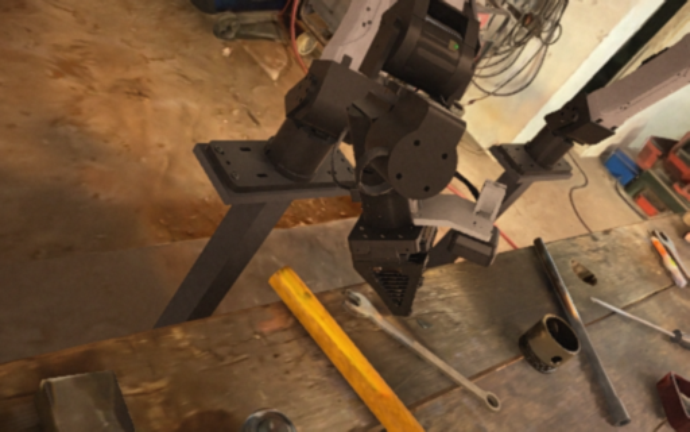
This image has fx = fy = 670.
Prompt: Is the thin steel screwdriver at (681, 340) farther from the camera than the long steel bar at (612, 401), or is it the other way around?
Response: The thin steel screwdriver

Prompt: Is the wrench at (475, 390) farther from the camera than the long yellow bar at (356, 362), or is it the other way around?
Response: The wrench

Prompt: Is the point at (396, 235) farther from the camera than the metal piston at (547, 355), or is it the other way around?
Response: The metal piston at (547, 355)

Prompt: Is the point at (624, 95) farther from the camera than the point at (419, 141), or is it the other way around?
Response: The point at (624, 95)

Prompt: Is the point at (368, 366) farther from the camera than the point at (541, 138), or is it the other way around?
Response: The point at (541, 138)

Prompt: Is the point at (631, 77) farther from the camera than the point at (488, 253), or is it the other way around?
Response: The point at (631, 77)

